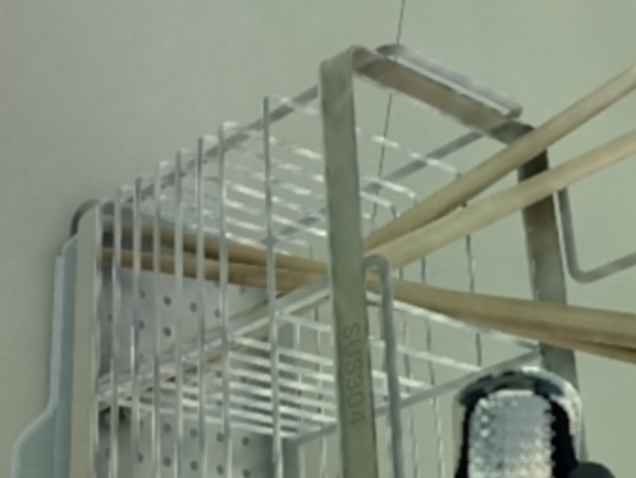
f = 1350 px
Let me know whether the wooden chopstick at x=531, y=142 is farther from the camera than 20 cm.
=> Yes.
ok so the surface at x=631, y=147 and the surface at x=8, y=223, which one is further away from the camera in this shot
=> surface at x=8, y=223
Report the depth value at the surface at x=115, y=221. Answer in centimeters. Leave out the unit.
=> 41.6
